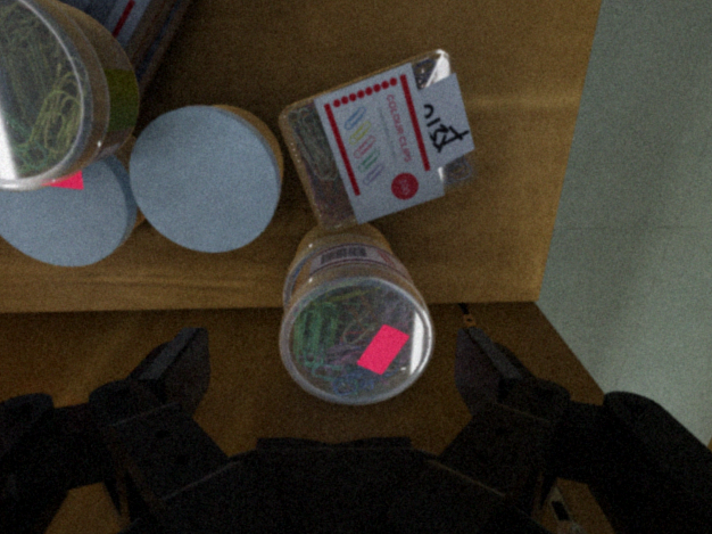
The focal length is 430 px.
Right now, the clear paper clip tub located at (x=344, y=256) is 3.7 cm from the gripper tips.
Ignoring sideways offset, the spot at pixel (x=437, y=432) is ahead of the fingertips along the gripper's axis by 0.7 cm.
To aim the arm at the spot at pixel (x=437, y=432), jog it 4.1 cm right and 4.1 cm down.
